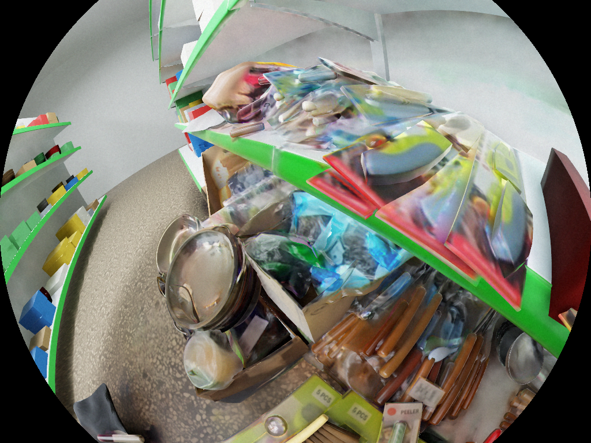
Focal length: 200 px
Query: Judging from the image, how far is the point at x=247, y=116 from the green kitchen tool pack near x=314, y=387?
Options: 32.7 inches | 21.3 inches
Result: 21.3 inches
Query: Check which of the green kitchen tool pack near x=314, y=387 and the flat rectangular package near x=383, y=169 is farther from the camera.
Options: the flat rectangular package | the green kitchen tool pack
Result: the green kitchen tool pack
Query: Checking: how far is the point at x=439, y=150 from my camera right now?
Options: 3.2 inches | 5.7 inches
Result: 5.7 inches
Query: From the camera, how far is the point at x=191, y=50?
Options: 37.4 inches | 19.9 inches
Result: 19.9 inches
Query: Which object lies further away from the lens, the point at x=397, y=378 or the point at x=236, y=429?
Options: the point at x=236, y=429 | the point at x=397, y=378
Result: the point at x=236, y=429
